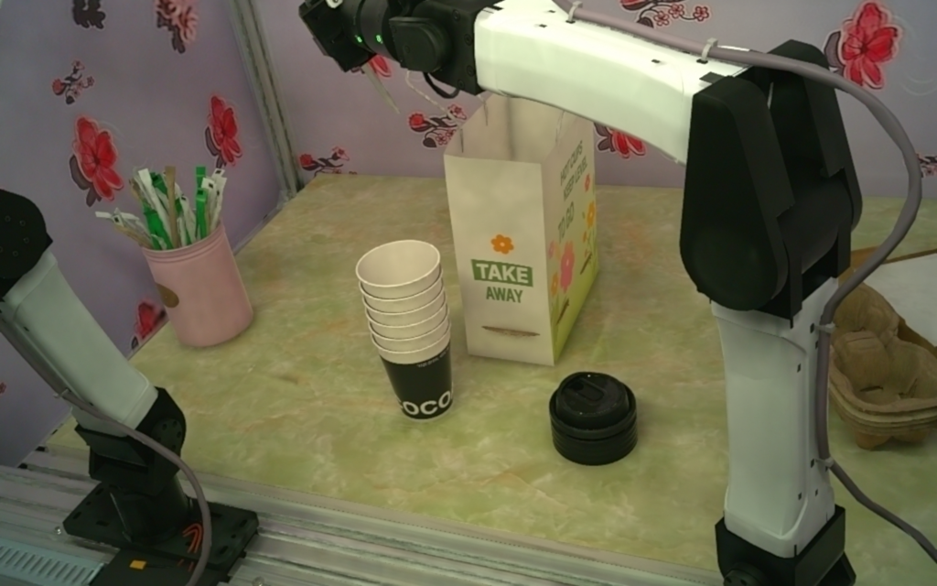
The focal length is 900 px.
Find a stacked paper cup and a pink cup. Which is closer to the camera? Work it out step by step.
Stacked paper cup: at (409, 269), depth: about 97.7 cm
Pink cup: at (200, 316), depth: about 116.7 cm
Comparison: 97.7 < 116.7
Closer: stacked paper cup
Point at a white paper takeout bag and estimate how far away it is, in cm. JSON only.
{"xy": [526, 211], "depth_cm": 95.3}
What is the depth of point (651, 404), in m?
0.985
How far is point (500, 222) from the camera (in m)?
0.976
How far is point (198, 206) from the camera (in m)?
1.097
